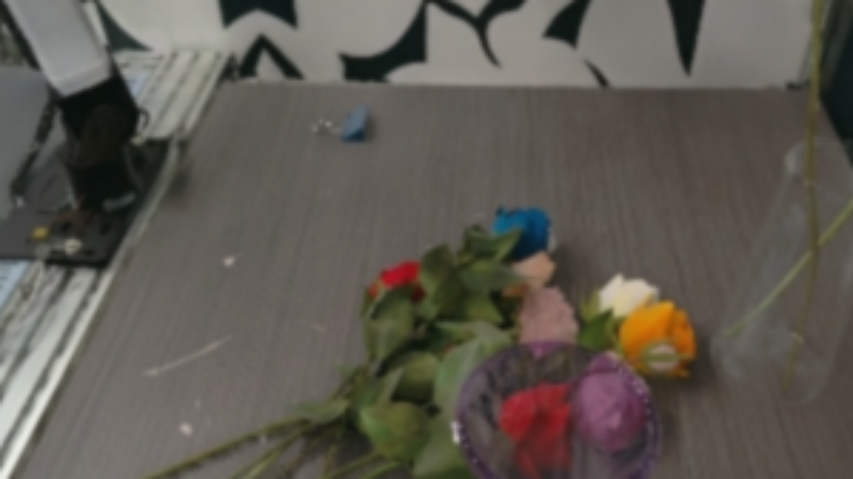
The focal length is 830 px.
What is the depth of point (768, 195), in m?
0.829
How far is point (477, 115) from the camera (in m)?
0.961
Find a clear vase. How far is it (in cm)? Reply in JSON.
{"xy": [791, 329], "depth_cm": 59.2}
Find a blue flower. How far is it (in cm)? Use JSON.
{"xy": [509, 232], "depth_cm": 70.1}
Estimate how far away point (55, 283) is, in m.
0.782
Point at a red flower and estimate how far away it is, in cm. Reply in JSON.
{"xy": [395, 292], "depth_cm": 69.3}
